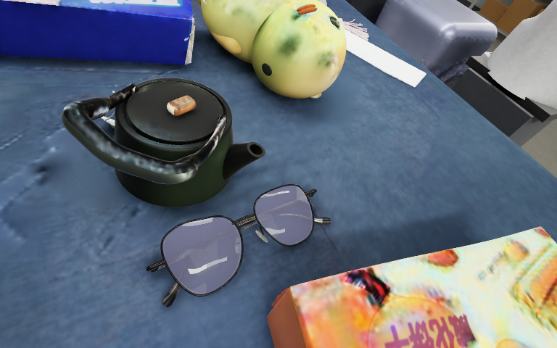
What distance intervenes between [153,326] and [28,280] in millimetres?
78

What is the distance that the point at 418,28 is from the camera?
65.9 centimetres

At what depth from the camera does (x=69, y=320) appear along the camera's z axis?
6.59 inches

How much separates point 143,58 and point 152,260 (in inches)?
9.06

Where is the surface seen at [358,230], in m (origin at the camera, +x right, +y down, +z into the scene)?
(0.069, 0.049, 0.256)

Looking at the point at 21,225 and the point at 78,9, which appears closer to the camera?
the point at 21,225

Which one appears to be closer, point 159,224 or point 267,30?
point 159,224

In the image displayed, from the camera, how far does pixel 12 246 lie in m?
0.184

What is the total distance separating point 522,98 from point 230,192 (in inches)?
21.23

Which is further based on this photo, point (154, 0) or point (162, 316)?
point (154, 0)

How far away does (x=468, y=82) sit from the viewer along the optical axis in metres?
0.568

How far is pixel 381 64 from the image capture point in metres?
0.472

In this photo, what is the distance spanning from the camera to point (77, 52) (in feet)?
0.983

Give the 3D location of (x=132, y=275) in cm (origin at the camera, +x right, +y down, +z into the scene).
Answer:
(-9.3, 6.4, 19.0)

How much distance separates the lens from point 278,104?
1.125ft

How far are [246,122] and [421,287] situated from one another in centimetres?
21.4

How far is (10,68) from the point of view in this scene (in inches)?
10.88

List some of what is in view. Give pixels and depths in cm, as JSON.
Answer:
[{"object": "black framed eyeglasses", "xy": [209, 267], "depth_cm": 19.4}, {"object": "dark teapot", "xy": [188, 176], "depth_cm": 15.9}, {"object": "white bookmark", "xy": [374, 54], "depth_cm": 49.1}]
